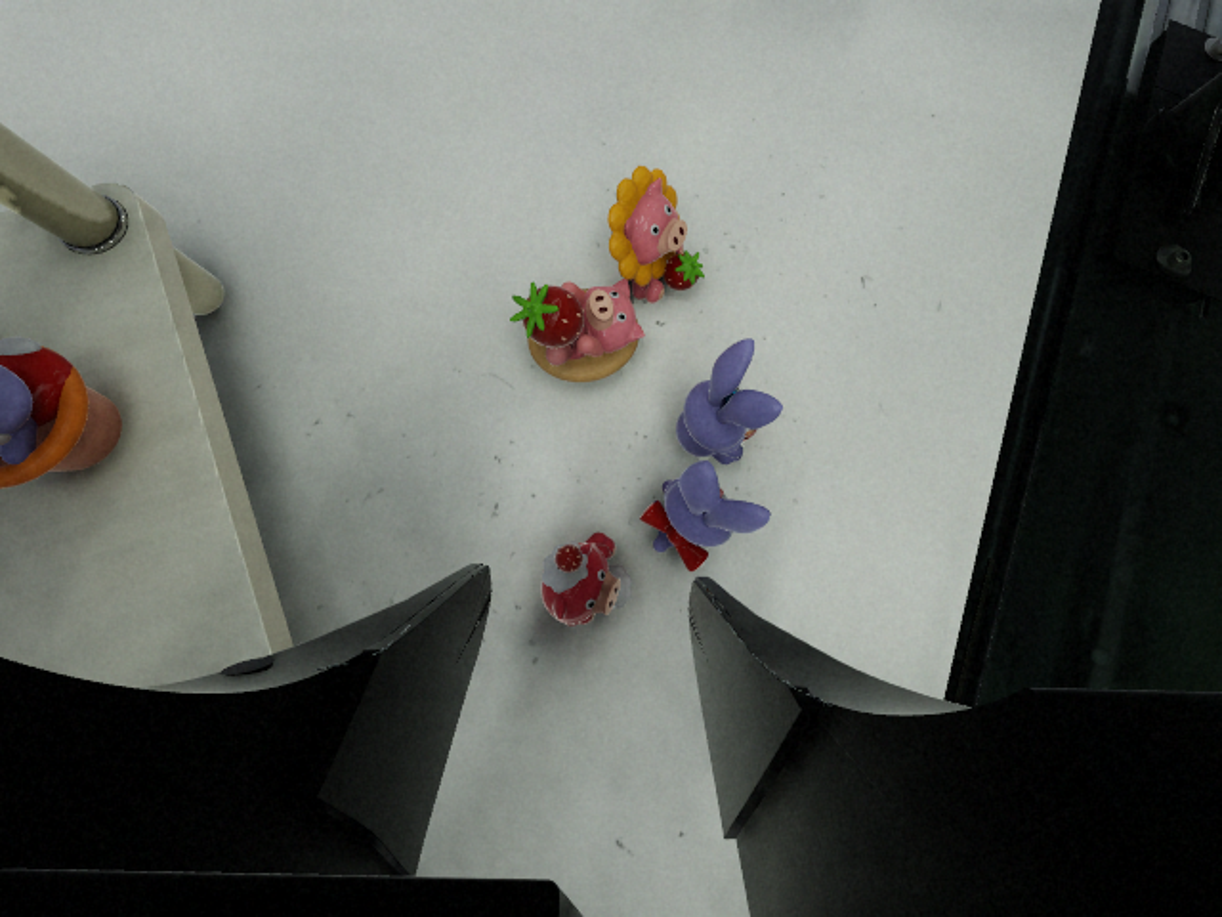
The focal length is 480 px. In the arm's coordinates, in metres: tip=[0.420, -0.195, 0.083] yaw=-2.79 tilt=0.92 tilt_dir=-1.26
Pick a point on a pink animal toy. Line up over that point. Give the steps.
Pink animal toy: pixel (589, 333)
Where the gripper would land: (584, 557)
Gap right in the image ≈ -0.002 m
Gap up in the image ≈ 0.117 m
Image right, in the arm's axes = (cos(yaw), sin(yaw)) = (cos(-2.79), sin(-2.79)) = (-0.939, -0.344)
Image up, in the arm's axes = (-sin(yaw), cos(yaw)) = (0.344, -0.939)
Move = gap right × image right + gap up × image up = -0.002 × (-0.939, -0.344) + 0.117 × (0.344, -0.939) = (0.042, -0.109) m
Target = tip + move = (0.420, -0.195) + (0.042, -0.109) = (0.462, -0.304) m
Length of the move = √(0.042² + (-0.109)²) = 0.117 m
Lined up already (within 0.02 m)? 0.117 ≥ 0.02, so no
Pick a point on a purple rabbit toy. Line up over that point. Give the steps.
Purple rabbit toy: pixel (694, 509)
Where the gripper would land: (584, 557)
Gap right in the image ≈ 0.046 m
Gap up in the image ≈ 0.021 m
Image right, in the arm's axes = (cos(yaw), sin(yaw)) = (cos(-2.79), sin(-2.79)) = (-0.939, -0.344)
Image up, in the arm's axes = (-sin(yaw), cos(yaw)) = (0.344, -0.939)
Move = gap right × image right + gap up × image up = 0.046 × (-0.939, -0.344) + 0.021 × (0.344, -0.939) = (-0.036, -0.036) m
Target = tip + move = (0.420, -0.195) + (-0.036, -0.036) = (0.384, -0.231) m
Length of the move = √((-0.036)² + (-0.036)²) = 0.051 m
Lined up already (within 0.02 m)? 0.051 ≥ 0.02, so no
